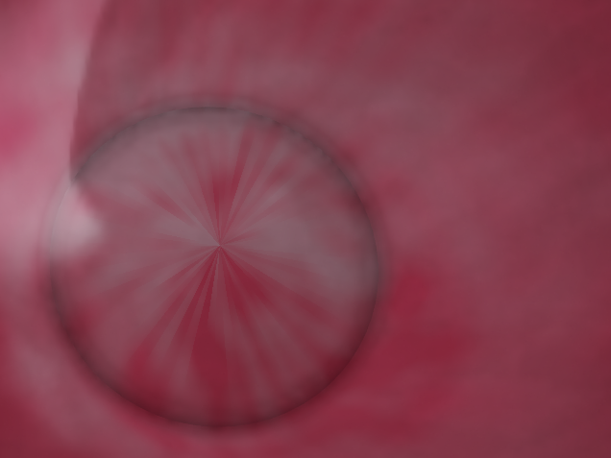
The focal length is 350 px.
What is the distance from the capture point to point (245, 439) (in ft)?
0.26

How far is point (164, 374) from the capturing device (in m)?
0.09

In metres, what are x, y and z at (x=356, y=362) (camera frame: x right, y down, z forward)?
(0.016, 0.042, 0.103)

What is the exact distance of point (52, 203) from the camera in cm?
8.9

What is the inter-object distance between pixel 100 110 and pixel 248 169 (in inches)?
2.18

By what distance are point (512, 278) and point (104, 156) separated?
4.94 inches

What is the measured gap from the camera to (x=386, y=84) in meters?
0.10

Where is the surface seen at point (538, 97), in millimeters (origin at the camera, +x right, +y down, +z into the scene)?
(55, -31, 66)

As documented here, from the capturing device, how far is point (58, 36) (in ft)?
0.20

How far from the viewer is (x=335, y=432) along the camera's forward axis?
0.07 m

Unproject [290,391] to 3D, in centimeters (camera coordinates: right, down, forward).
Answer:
(-0.5, 4.9, 9.7)

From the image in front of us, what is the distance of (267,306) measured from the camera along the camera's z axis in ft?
0.35

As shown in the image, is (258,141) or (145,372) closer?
(145,372)

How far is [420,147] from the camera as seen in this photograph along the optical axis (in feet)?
0.34

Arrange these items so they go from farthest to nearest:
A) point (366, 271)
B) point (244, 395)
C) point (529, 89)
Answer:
point (366, 271)
point (244, 395)
point (529, 89)

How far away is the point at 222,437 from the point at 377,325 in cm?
5.9

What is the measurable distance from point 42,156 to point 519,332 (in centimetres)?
12.5

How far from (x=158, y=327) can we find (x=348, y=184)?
0.08 metres

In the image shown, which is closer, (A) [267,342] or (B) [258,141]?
(A) [267,342]

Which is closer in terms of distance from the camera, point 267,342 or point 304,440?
point 304,440

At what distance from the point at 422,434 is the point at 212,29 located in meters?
0.12

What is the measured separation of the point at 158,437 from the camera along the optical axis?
0.222 feet

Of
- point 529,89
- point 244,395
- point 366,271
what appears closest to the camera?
point 529,89
